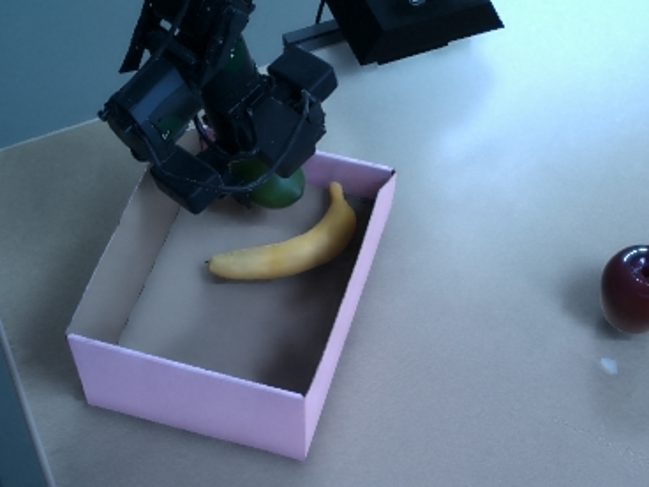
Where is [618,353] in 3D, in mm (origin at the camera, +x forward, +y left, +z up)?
(1186, -275, -103)

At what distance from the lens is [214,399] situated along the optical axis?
1.071m

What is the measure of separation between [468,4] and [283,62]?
0.271m

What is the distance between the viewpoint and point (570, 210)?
4.221 ft

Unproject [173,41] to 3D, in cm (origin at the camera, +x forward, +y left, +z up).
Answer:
(103.3, 12.2, 16.3)

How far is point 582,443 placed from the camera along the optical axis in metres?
1.131

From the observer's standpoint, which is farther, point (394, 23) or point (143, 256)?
point (394, 23)

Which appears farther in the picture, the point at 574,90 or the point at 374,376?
the point at 574,90

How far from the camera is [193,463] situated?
1.121 meters

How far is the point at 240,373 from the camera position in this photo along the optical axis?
1.171 m

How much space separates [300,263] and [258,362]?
0.105 meters

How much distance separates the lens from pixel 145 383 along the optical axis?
3.563ft

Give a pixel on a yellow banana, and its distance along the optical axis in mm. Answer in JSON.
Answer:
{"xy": [320, 240], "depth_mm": 1217}

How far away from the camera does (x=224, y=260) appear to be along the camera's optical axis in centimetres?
120.9

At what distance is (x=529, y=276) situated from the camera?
1239 mm

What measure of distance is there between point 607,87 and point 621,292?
331mm

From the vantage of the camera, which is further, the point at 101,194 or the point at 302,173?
the point at 101,194

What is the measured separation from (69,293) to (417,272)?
13.17 inches
